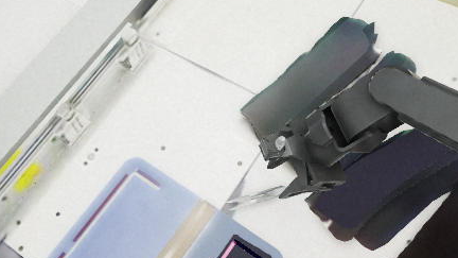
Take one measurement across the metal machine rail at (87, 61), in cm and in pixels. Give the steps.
Actual size: about 16.1 cm
Edges: (57, 33), (115, 87)
Apparent size = sqrt((115 - 57)^2 + (87 - 33)^2) = 79 px
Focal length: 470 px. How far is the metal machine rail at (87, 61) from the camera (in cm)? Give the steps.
Distance = focal length * actual size / apparent size = 470 * 16.1 / 79 = 95.8 cm
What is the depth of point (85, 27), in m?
0.96
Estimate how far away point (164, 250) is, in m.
0.81
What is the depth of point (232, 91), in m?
0.94
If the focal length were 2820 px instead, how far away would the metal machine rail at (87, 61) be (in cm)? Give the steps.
Distance = focal length * actual size / apparent size = 2820 * 16.1 / 79 = 574.7 cm
